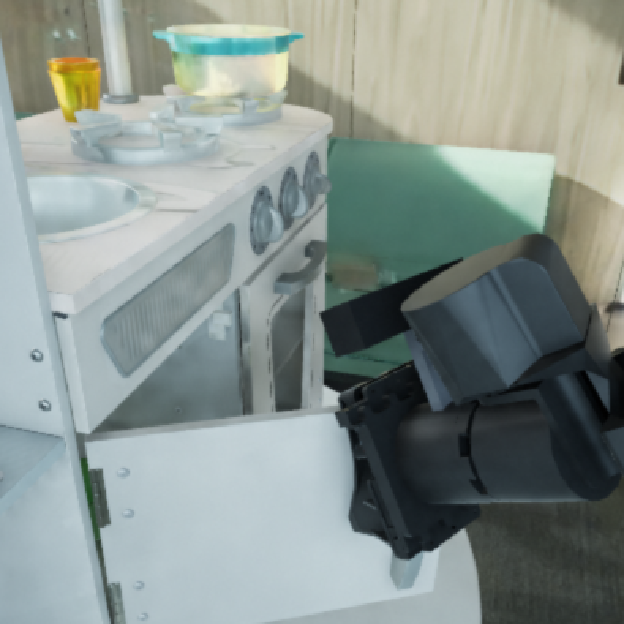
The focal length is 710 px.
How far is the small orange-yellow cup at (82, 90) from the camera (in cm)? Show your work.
Real size ≈ 4.2 cm
Edge pixels: (55, 90), (99, 90)
Size in pixels = 99 - 55 = 44 px
Distance from the camera = focal length × real size / size in pixels = 710 × 4.2 / 44 = 67.8 cm
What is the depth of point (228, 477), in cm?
45.1
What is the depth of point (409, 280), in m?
0.373
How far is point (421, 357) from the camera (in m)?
0.373
